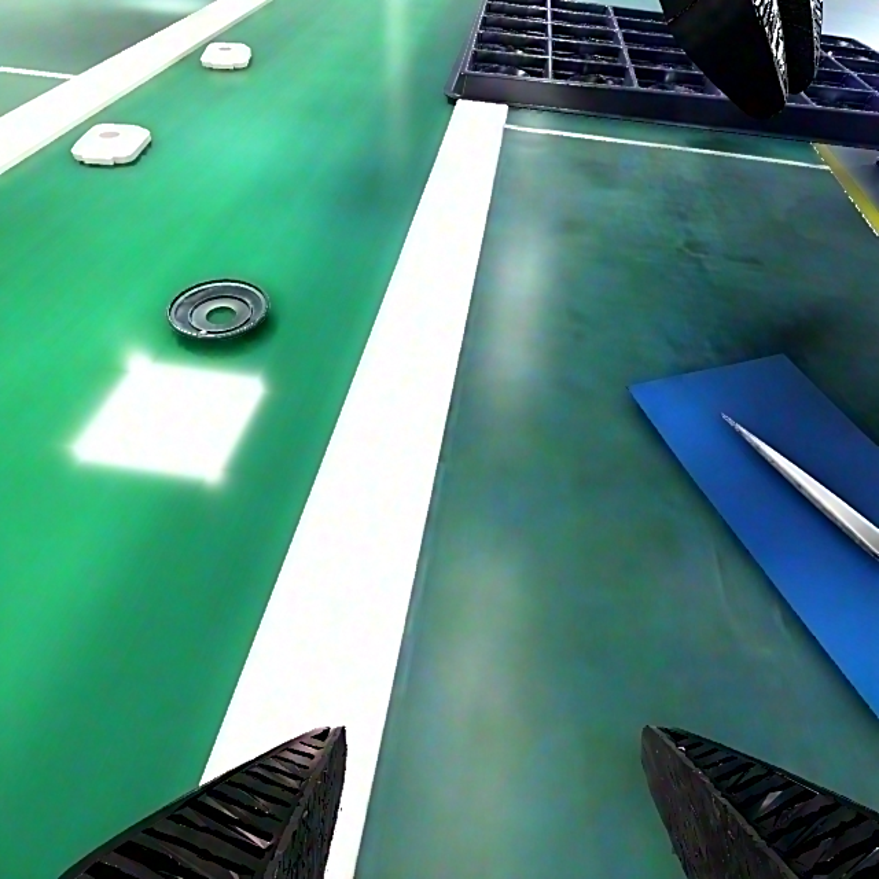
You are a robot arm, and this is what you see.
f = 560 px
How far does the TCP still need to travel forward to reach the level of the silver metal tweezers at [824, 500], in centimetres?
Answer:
8.4
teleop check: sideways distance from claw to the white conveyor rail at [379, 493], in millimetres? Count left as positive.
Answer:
32
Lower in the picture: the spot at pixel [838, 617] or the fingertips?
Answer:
The fingertips.
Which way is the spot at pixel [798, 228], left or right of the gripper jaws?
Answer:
right
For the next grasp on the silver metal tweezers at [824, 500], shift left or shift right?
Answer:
right
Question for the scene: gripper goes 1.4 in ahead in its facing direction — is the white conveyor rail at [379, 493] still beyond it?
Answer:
Yes.
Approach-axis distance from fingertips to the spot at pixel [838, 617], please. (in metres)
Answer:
0.056
